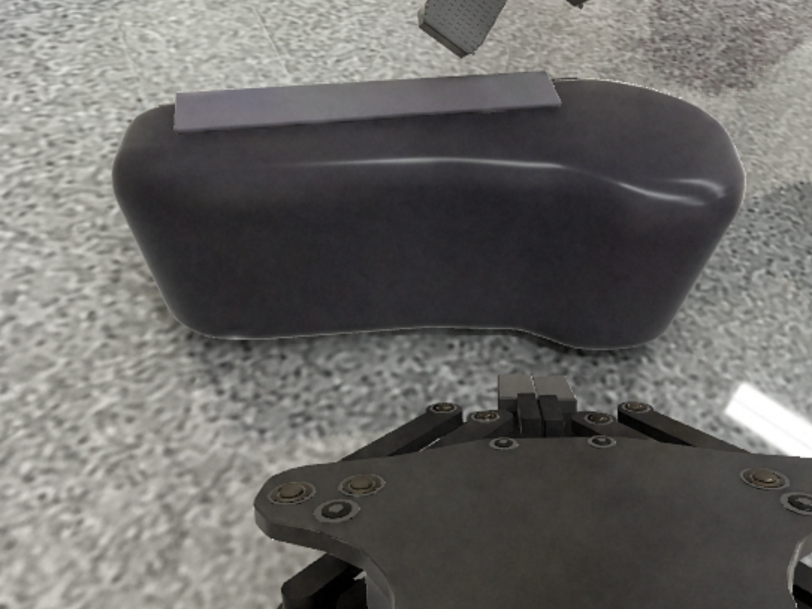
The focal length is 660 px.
What's the black rounded block's width? [mm] Answer: ~77 mm.
How long is the black rounded block please? [mm] Answer: ~156 mm.
